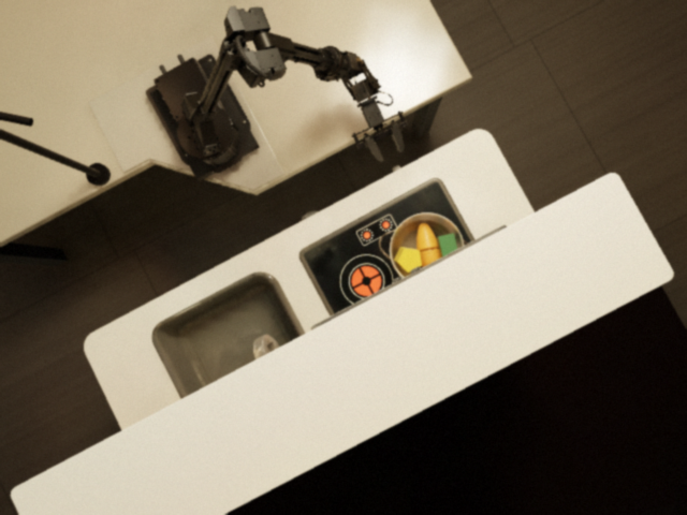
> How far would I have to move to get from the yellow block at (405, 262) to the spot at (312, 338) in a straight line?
Estimated: 382mm.
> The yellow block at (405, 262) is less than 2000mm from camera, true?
yes
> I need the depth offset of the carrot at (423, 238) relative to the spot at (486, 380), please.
Close to -563mm.
